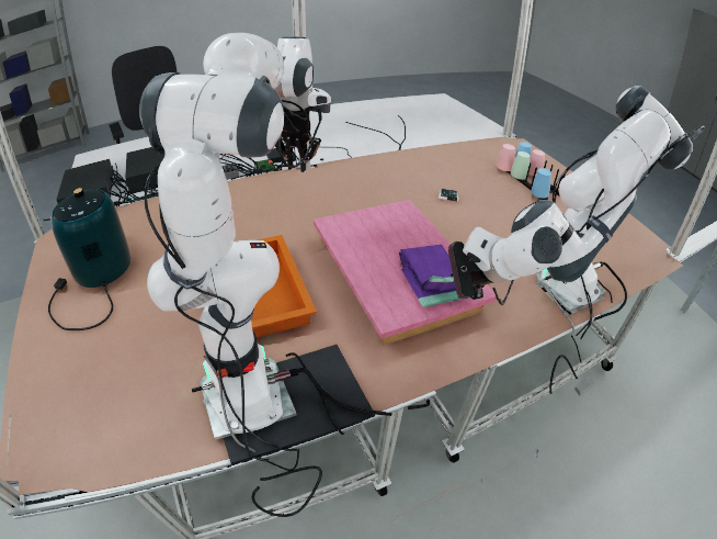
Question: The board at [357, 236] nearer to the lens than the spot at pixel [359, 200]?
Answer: Yep.

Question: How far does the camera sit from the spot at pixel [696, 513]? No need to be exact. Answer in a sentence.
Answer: Its depth is about 1.3 m.

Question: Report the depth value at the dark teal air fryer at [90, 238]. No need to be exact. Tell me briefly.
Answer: Looks like 1.1 m.

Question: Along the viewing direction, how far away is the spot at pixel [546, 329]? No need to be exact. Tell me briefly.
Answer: About 1.2 m.

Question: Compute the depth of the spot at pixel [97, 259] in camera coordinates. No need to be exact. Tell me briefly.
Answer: Close to 1.2 m.

